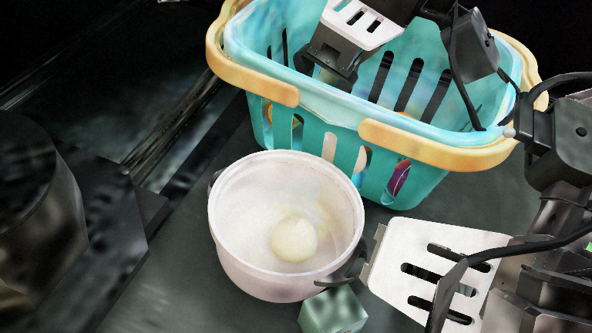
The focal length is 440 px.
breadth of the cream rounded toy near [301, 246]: 4.1 centimeters.
